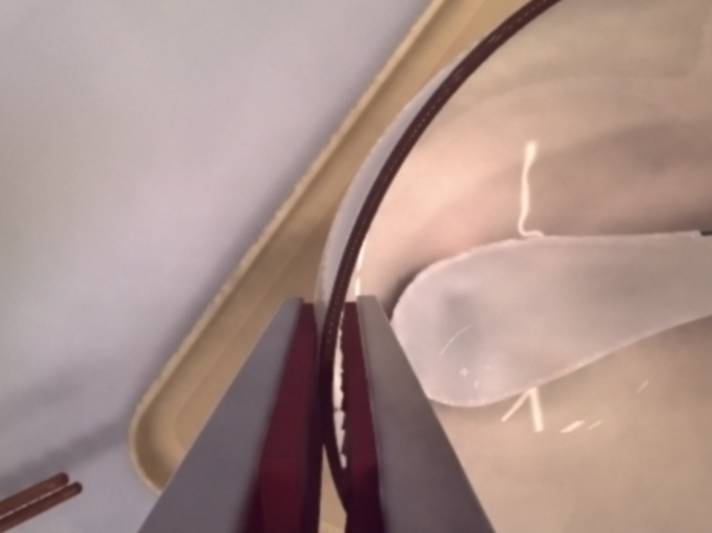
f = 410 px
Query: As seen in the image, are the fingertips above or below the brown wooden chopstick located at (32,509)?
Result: Above.
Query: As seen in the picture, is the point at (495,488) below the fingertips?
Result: Yes.
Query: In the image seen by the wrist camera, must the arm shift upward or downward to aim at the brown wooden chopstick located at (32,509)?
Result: Down.
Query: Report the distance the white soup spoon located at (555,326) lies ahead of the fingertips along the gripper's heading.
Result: 33 millimeters.
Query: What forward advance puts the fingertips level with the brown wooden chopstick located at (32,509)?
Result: 48 millimeters.
